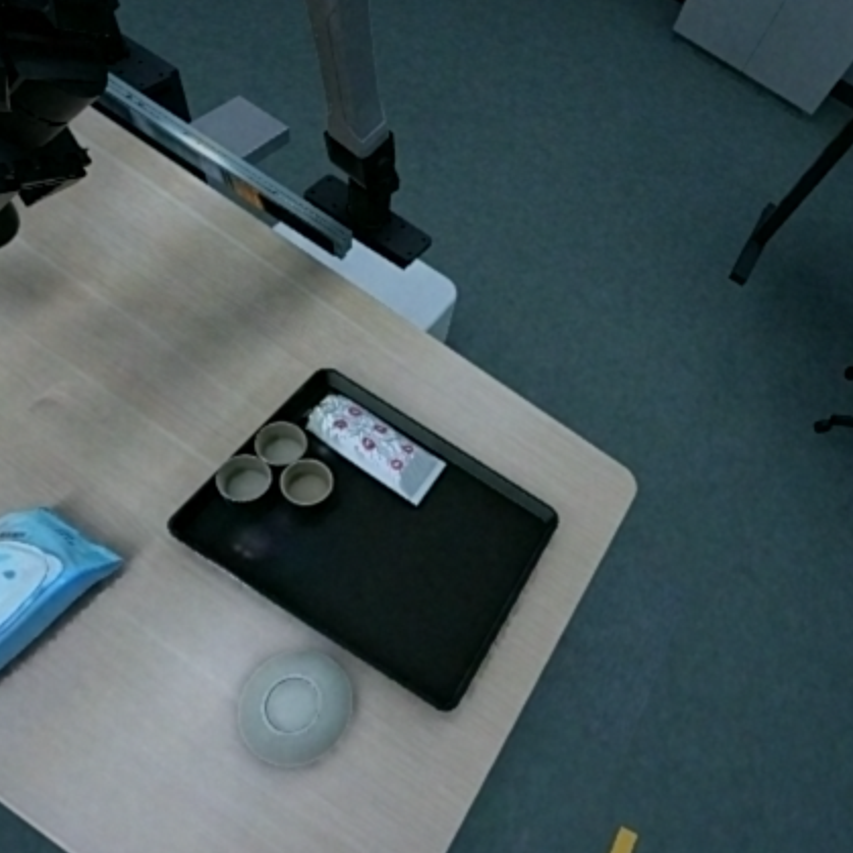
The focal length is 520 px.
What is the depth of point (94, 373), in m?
0.629
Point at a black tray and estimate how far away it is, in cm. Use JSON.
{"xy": [375, 544], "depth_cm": 61.8}
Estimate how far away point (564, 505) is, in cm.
70.2
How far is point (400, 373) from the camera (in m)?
0.726
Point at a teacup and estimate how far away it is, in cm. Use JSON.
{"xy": [312, 489], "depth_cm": 62.0}
